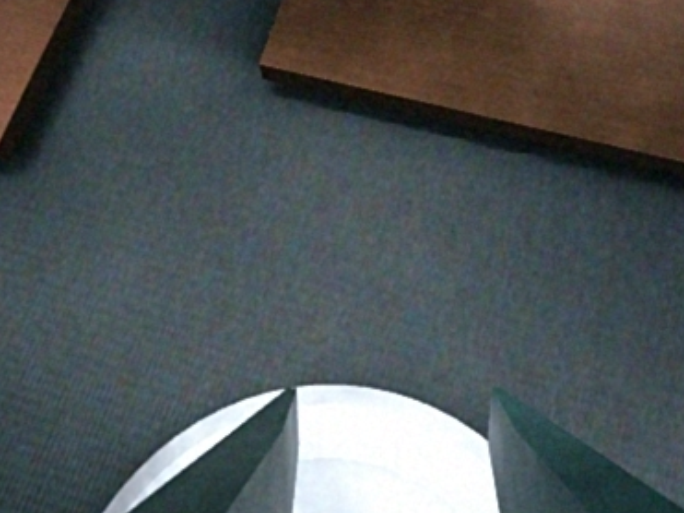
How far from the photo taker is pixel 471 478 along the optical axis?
13.1cm

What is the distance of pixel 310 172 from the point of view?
16.2 cm

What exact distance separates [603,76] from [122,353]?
0.464 ft

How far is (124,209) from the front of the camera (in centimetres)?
16.0

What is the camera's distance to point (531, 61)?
0.523 feet

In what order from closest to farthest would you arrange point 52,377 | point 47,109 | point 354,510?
point 354,510, point 52,377, point 47,109

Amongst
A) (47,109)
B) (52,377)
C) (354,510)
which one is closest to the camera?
(354,510)

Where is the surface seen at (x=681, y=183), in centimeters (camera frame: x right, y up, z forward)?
(9.1, 1.9, 15.7)

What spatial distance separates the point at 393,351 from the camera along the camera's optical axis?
0.145 meters

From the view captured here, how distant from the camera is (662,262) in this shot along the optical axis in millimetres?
150

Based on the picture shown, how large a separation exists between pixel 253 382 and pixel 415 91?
8.5 centimetres

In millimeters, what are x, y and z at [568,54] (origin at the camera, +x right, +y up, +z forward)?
(61, 53, 160)

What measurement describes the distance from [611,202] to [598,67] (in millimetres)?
36

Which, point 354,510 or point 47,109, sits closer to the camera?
point 354,510

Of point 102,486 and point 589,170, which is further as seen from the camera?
point 589,170

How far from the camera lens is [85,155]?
16.6 cm

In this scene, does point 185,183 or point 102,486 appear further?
point 185,183

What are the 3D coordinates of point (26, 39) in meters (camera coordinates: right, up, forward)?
(-0.083, 0.057, 0.167)

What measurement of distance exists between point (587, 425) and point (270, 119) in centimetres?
11.3

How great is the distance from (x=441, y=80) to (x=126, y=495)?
12.7 centimetres

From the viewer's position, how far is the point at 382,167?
0.530ft

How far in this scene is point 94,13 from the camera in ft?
0.592

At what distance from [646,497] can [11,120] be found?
6.46 inches
